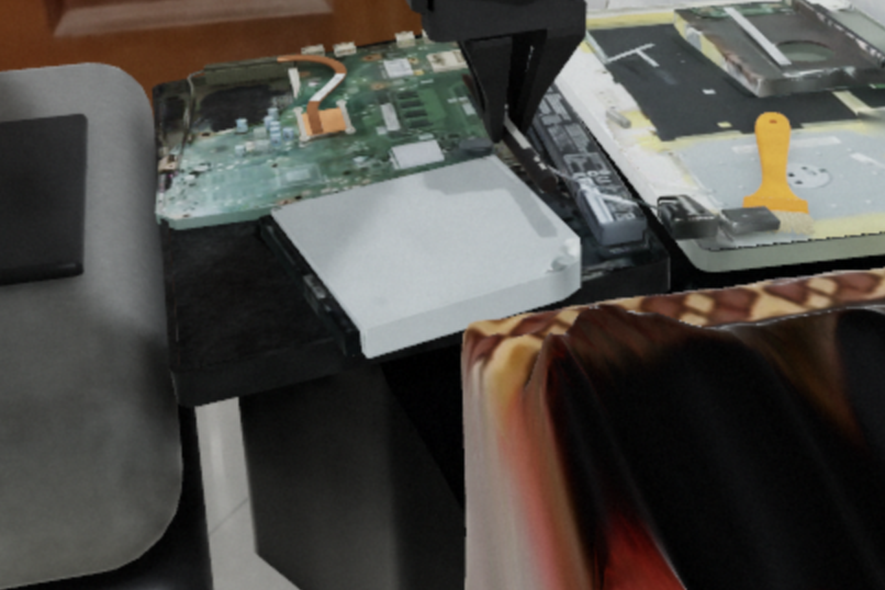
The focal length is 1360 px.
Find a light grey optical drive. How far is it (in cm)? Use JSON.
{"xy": [362, 254], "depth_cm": 62.2}
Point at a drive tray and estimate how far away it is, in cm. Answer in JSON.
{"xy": [746, 24], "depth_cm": 88.1}
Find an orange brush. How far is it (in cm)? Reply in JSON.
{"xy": [794, 208], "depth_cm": 66.4}
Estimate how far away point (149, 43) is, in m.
1.193
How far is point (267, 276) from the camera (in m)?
0.654
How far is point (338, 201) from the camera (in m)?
0.671
